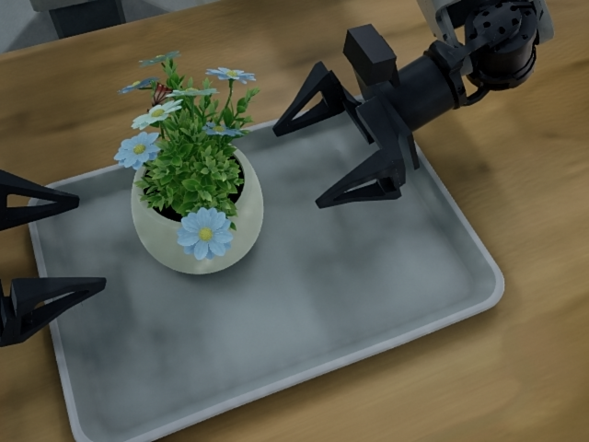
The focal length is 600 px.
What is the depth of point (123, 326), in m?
0.525
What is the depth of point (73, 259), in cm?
55.8
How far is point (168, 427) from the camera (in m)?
0.462
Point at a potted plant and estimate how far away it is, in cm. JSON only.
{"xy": [209, 227], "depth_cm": 44.2}
